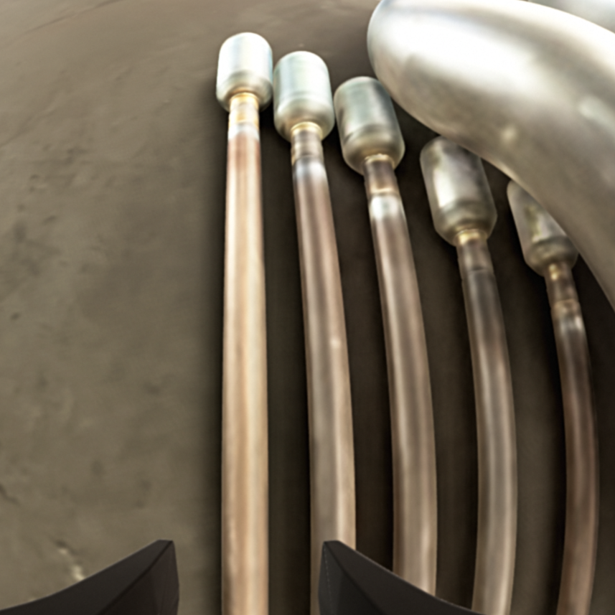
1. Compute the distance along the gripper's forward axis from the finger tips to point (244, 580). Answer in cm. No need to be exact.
Roughly 3 cm
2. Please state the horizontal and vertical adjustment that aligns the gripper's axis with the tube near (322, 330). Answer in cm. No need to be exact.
Right by 2 cm and up by 4 cm
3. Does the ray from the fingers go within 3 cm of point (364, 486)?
No
